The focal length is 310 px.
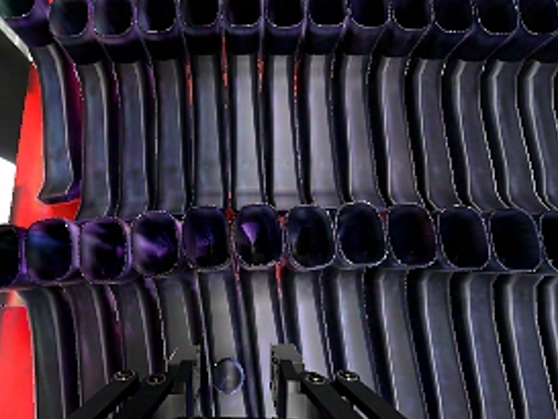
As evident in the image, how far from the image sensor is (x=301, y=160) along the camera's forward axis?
0.213 meters

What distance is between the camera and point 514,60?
231 millimetres

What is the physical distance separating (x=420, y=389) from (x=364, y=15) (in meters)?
0.234

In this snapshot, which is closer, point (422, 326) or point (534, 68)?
point (422, 326)

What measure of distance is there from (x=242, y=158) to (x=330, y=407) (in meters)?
0.149

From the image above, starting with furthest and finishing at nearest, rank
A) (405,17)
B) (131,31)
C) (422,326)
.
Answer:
(405,17)
(422,326)
(131,31)

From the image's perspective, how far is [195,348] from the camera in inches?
4.23

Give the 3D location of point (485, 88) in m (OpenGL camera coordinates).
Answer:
(0.136, 0.084, -0.240)

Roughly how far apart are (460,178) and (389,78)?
0.268 feet

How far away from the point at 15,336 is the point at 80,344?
53 mm

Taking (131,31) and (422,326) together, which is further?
(422,326)

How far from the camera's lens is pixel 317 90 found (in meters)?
0.216

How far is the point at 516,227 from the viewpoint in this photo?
0.189 metres

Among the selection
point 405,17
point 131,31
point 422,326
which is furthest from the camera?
point 405,17

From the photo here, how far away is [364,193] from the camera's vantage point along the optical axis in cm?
20.5

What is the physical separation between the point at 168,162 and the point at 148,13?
0.098 m

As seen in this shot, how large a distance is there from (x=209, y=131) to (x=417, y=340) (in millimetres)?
180

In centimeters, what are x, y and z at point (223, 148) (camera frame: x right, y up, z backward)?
(-4.1, 4.1, -20.0)

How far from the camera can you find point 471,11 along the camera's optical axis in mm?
208

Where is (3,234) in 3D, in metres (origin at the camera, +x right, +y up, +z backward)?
(-0.151, -0.013, -0.141)

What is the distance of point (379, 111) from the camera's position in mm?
223

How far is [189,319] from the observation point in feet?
0.555
